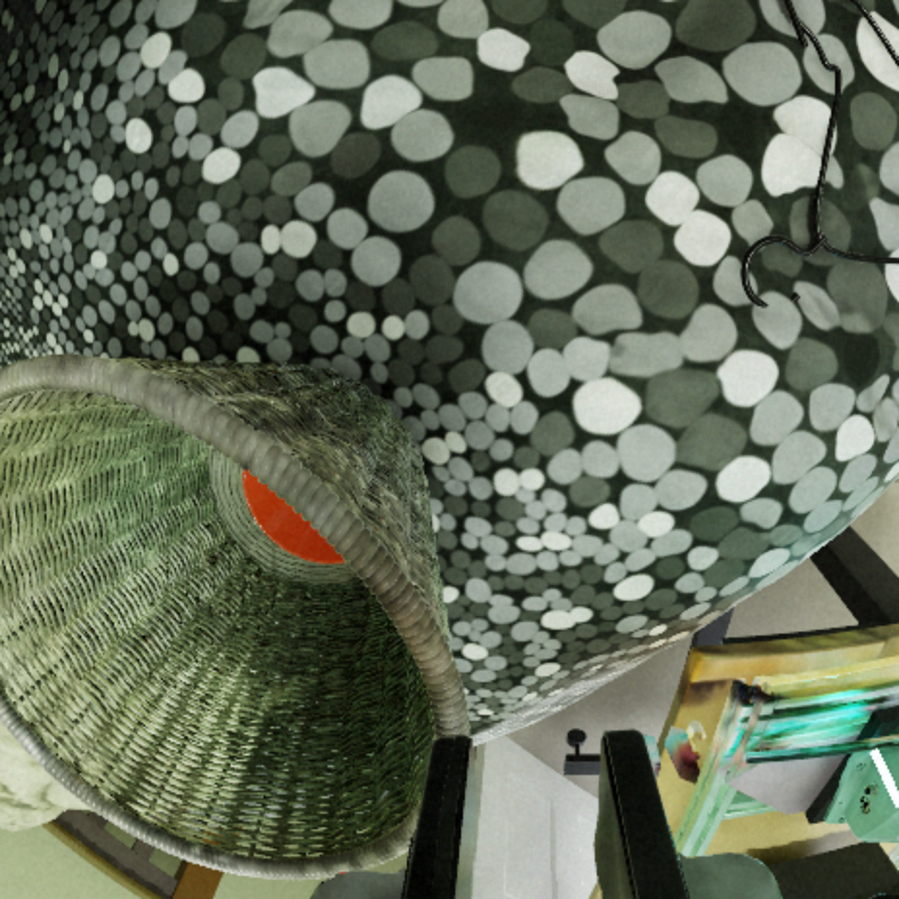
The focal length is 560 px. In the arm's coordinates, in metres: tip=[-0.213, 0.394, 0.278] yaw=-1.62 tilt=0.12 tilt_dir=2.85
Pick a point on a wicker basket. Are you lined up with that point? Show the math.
Wicker basket: at (398, 620)
Spot straight below the gripper: (531, 353)
Gap right in the image ~ -0.042 m
Gap up in the image ~ -0.029 m
Image right, in the arm's axes = (cos(yaw), sin(yaw)) = (cos(-1.62), sin(-1.62)) = (-0.049, -0.999)
Image up, in the arm's axes = (-sin(yaw), cos(yaw)) = (0.999, -0.049)
Move = gap right * image right + gap up * image up = -0.042 * (-0.049, -0.999) + (-0.029) * (0.999, -0.049) = (-0.027, 0.043) m
Goal = tip + move = (-0.213, 0.394) + (-0.027, 0.043) = (-0.240, 0.437) m
Length of the move = sqrt((-0.027)**2 + 0.043**2) = 0.051 m
Lined up (within 0.02 m)? 0.051 >= 0.02, so no
